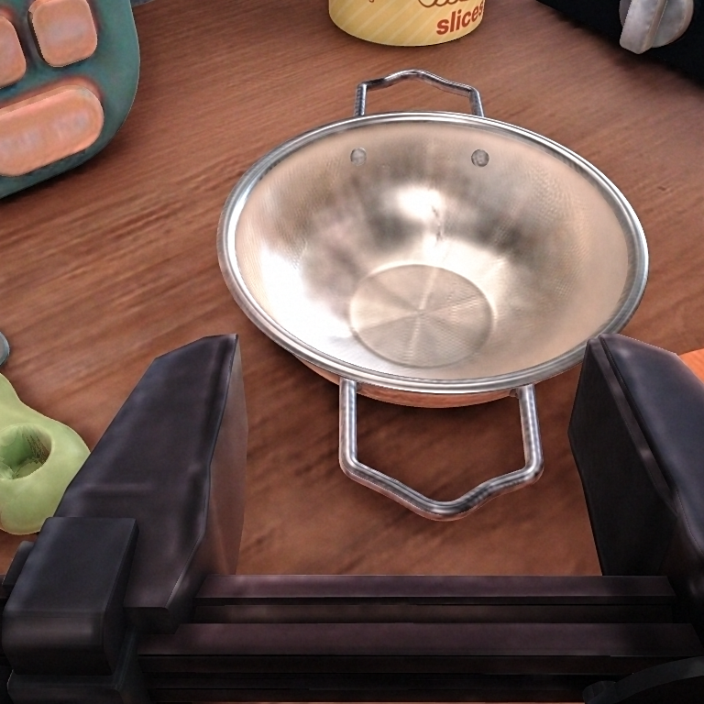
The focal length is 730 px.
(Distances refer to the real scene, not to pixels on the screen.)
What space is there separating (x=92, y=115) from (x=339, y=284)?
93mm

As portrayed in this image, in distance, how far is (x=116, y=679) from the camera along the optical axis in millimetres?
71

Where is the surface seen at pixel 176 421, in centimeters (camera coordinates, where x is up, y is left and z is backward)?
(-0.9, 2.2, -9.4)

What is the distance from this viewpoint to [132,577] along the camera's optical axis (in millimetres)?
77

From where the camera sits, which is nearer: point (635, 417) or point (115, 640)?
point (115, 640)

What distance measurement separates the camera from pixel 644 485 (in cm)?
8.7

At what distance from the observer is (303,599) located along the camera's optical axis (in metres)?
0.081

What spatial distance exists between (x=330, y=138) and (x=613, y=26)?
15.7 centimetres

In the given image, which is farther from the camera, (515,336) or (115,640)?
(515,336)

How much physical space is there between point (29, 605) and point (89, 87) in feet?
0.604

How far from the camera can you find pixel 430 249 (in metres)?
0.206

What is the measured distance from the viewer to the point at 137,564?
7.8cm

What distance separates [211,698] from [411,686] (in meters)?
0.022

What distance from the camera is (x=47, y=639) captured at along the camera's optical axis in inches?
2.71

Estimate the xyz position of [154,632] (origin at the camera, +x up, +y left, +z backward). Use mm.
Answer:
(-29, 21, -77)

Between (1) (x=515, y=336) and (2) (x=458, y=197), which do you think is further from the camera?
(2) (x=458, y=197)

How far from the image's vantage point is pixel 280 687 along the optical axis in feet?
0.261

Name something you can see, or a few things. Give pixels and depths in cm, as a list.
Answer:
- silver metal pan (359, 234): 20.5 cm
